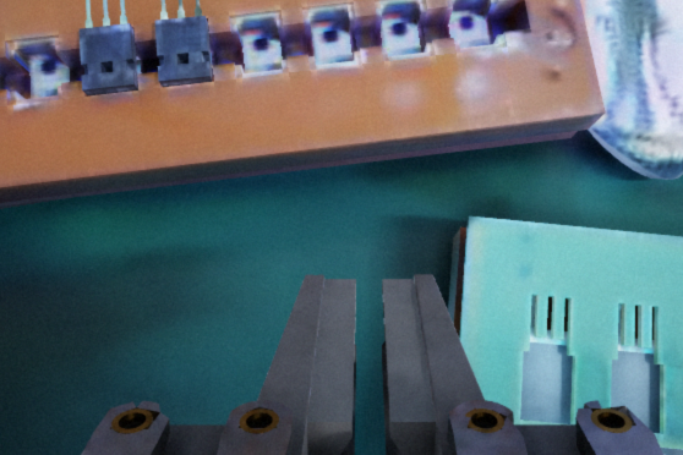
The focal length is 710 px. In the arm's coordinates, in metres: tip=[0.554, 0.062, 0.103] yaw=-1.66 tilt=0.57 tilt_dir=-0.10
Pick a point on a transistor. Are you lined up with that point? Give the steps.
Transistor: pixel (191, 36)
Going straight down, the gripper lands at: (366, 340)
Error right in the image: about -0.055 m
Error up in the image: about 0.091 m
Image right, in the arm's axes = (cos(yaw), sin(yaw)) = (cos(-1.66), sin(-1.66)) = (-0.089, -0.996)
Image up, in the arm's axes = (-sin(yaw), cos(yaw)) = (0.996, -0.089)
Move = error right * image right + error up * image up = -0.055 * (-0.089, -0.996) + 0.091 * (0.996, -0.089) = (0.096, 0.047) m
Goal = tip + move = (0.554, 0.062) + (0.096, 0.047) = (0.650, 0.109) m
Distance to move = sqrt(0.096^2 + 0.047^2) = 0.107 m
Lined up (within 0.02 m)? 0.107 >= 0.02, so no
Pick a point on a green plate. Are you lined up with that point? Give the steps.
Green plate: pixel (548, 341)
Going straight down, the gripper lands at: (366, 340)
Error right in the image: about 0.059 m
Error up in the image: about -0.002 m
Image right, in the arm's axes = (cos(yaw), sin(yaw)) = (cos(-1.66), sin(-1.66)) = (-0.089, -0.996)
Image up, in the arm's axes = (-sin(yaw), cos(yaw)) = (0.996, -0.089)
Move = error right * image right + error up * image up = 0.059 * (-0.089, -0.996) + (-0.002) * (0.996, -0.089) = (-0.007, -0.059) m
Goal = tip + move = (0.554, 0.062) + (-0.007, -0.059) = (0.547, 0.003) m
Distance to move = sqrt((-0.007)^2 + (-0.059)^2) = 0.059 m
Lined up (within 0.02 m)? 0.059 >= 0.02, so no
